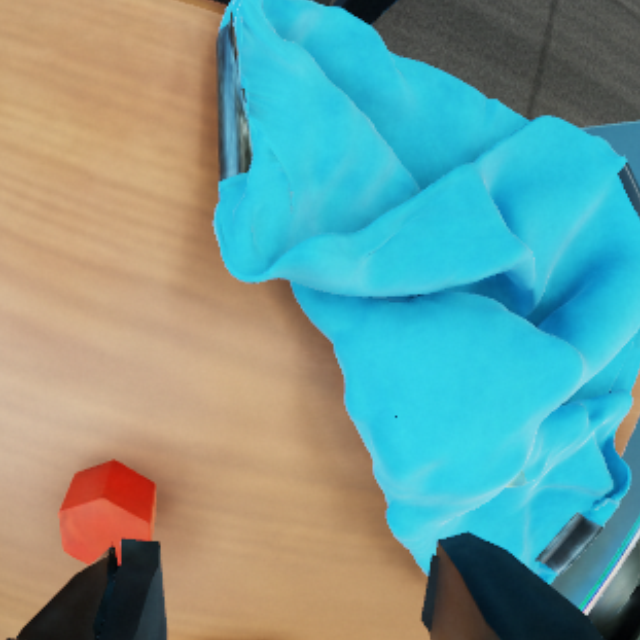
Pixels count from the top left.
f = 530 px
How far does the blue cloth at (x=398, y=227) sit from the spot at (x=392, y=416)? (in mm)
about 54 mm

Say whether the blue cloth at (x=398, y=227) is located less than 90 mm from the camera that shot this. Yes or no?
no

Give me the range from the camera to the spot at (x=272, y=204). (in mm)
about 135 mm

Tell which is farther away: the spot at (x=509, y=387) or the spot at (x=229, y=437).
the spot at (x=229, y=437)

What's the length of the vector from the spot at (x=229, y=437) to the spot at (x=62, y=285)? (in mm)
about 78 mm

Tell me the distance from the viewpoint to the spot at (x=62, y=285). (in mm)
about 160 mm

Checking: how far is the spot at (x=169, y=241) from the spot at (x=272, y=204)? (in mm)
about 46 mm

